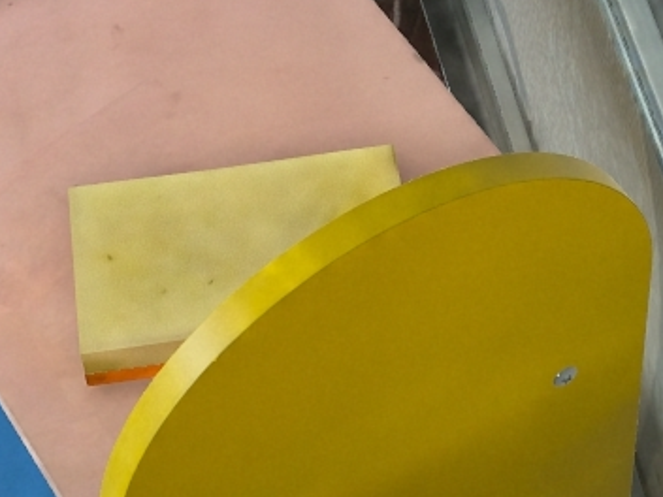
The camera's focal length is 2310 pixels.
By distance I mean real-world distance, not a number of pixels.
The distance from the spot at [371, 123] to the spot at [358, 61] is 30 millimeters.
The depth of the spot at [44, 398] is 784 millimeters.
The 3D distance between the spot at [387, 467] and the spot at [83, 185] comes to 162 millimeters.
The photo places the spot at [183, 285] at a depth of 782 millimeters.
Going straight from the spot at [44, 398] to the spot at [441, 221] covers 186 millimeters.
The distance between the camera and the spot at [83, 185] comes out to 834 millimeters.
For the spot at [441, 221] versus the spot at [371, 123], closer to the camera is the spot at [441, 221].
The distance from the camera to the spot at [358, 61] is 859 millimeters.
